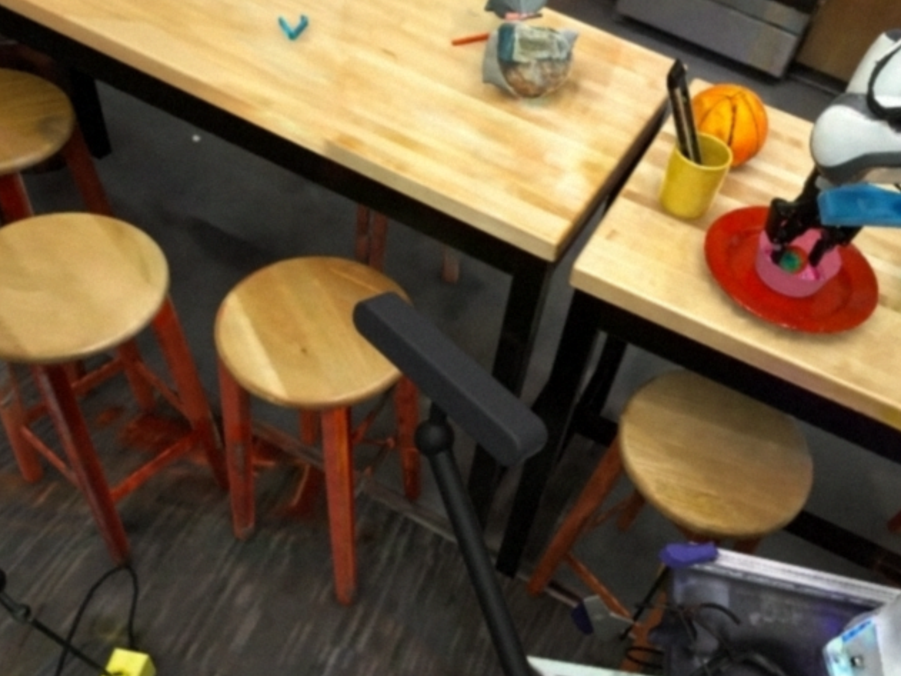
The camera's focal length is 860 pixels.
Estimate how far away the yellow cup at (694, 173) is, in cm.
127.5
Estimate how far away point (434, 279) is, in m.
2.48
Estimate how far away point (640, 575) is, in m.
1.99
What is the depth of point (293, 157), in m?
1.37
